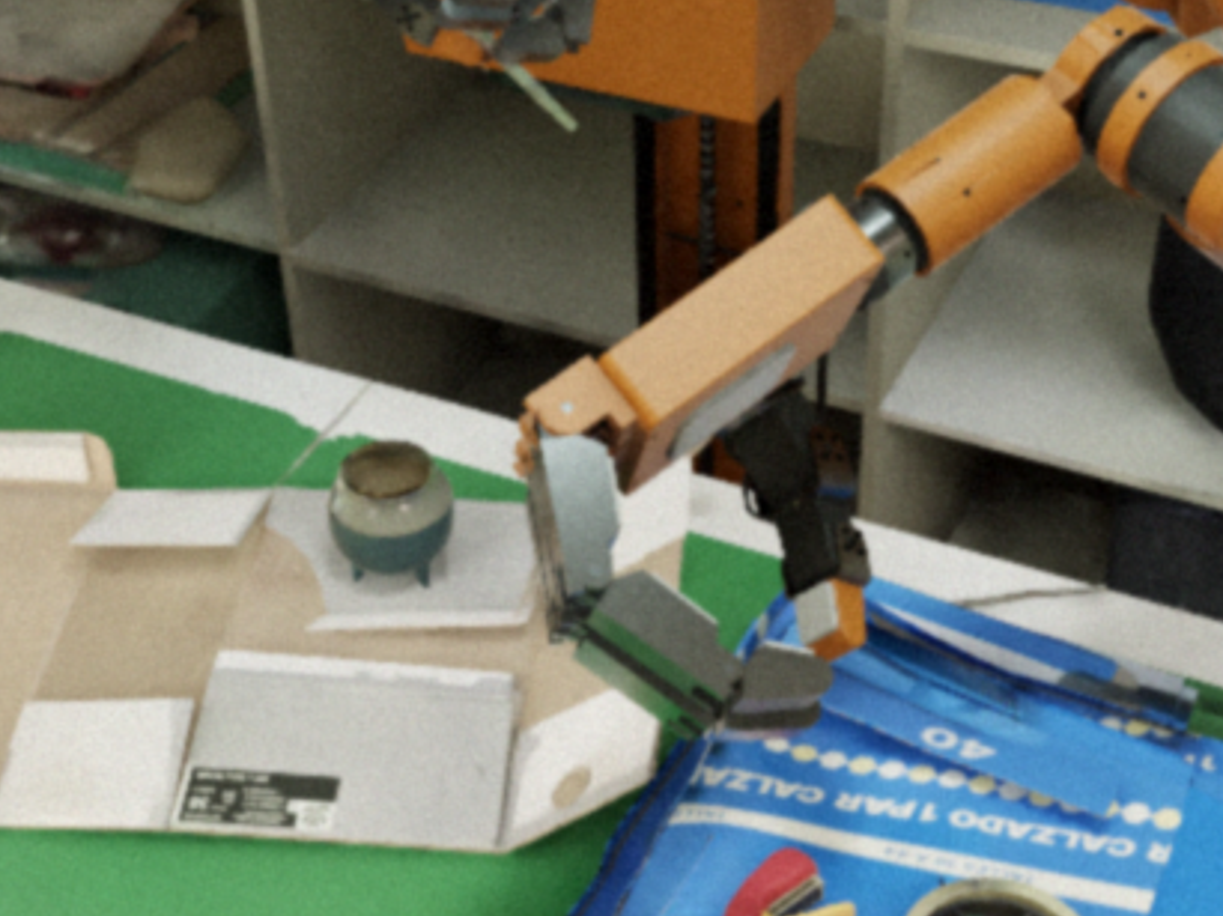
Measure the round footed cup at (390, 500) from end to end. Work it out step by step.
Actual size ≈ 8.9 cm
Opposite edges: (390, 438), (390, 575)
Size in pixels = 575 − 438 = 137 px
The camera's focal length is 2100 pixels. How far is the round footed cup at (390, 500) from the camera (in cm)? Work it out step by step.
Depth = focal length × actual size / size in pixels = 2100 × 8.9 / 137 = 136.4 cm
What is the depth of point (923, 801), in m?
1.066
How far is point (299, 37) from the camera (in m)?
2.468
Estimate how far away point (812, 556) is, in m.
0.952
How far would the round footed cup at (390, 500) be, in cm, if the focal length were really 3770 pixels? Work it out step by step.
Depth = focal length × actual size / size in pixels = 3770 × 8.9 / 137 = 244.9 cm
